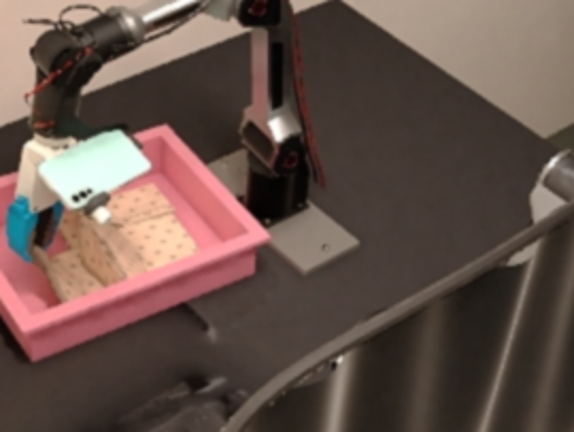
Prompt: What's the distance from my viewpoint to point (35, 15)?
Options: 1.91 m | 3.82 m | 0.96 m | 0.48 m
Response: 1.91 m

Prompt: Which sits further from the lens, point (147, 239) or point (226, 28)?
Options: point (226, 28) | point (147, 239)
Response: point (226, 28)

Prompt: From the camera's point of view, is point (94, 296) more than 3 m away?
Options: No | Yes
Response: No

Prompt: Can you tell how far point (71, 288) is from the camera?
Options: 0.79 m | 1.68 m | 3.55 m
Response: 1.68 m

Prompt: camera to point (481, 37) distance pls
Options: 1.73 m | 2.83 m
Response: 2.83 m

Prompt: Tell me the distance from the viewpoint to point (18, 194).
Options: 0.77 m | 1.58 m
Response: 1.58 m

